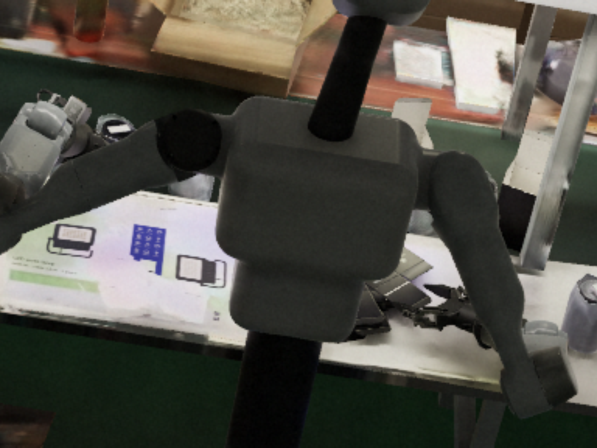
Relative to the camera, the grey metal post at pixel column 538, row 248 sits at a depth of 439 centimetres.
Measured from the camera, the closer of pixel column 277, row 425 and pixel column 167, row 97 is pixel column 277, row 425.
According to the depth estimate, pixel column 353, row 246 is 365 centimetres from the camera.
